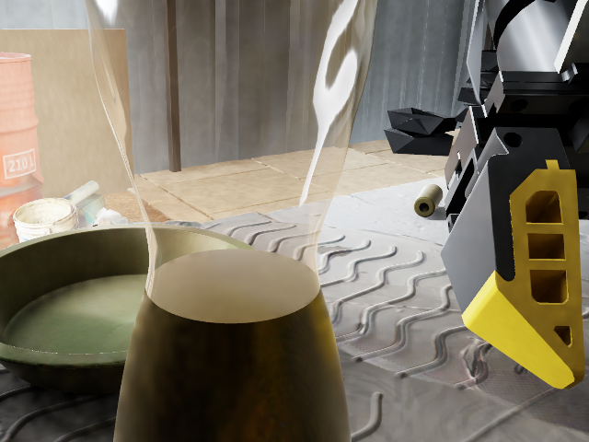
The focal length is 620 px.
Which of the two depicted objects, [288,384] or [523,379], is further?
[523,379]

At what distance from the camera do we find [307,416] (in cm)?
12.1

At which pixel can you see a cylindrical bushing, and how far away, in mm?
[433, 197], 433 mm

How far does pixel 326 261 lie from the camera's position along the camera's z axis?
351 millimetres

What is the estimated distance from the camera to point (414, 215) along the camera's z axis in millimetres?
440

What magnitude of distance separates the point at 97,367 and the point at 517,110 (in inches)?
6.49

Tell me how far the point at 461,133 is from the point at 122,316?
16.5 cm

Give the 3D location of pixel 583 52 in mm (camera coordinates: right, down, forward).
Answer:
(93, -55, 202)

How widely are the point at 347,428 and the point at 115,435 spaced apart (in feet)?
0.163

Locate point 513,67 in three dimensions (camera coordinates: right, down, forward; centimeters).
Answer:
(8.5, -6.0, 24.4)

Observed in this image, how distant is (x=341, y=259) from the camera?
0.357 meters

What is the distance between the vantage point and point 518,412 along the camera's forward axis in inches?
8.95

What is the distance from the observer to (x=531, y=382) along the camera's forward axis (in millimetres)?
246

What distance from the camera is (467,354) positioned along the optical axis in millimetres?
265

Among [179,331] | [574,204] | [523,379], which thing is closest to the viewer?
[179,331]

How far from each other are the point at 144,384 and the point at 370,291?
20.9 cm

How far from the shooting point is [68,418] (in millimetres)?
218

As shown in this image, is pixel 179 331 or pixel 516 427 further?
pixel 516 427
